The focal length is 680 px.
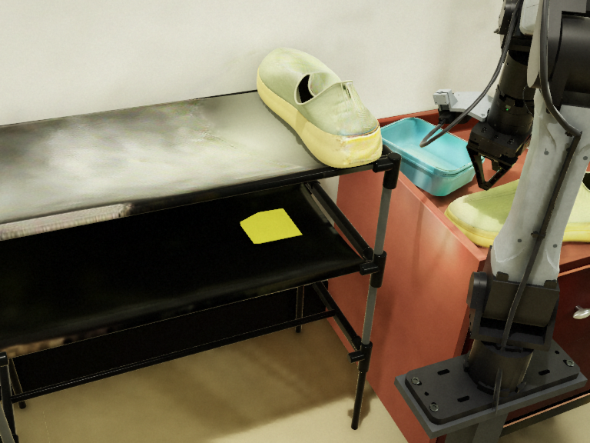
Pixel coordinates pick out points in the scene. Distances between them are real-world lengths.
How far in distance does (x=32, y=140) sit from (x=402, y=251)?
1.880 feet

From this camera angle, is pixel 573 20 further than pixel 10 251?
No

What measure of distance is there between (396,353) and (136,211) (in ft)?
1.941

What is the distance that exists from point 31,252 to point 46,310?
0.127 m

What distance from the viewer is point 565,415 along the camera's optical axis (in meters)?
1.279

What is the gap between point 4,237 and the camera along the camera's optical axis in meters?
0.729

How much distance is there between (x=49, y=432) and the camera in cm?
119.0

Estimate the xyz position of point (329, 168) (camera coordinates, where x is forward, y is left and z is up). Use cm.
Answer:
(86.1, -4.4, 6.7)

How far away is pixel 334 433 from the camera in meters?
1.220

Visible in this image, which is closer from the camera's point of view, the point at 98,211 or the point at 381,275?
the point at 98,211

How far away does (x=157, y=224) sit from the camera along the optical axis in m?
1.051

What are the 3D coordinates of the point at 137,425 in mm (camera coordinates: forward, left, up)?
(1211, 279, -363)

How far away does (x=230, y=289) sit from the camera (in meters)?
0.936

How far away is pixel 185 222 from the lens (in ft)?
3.482

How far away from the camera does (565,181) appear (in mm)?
618

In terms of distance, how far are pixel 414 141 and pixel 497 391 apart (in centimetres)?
59.4

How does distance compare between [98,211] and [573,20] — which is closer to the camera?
[573,20]
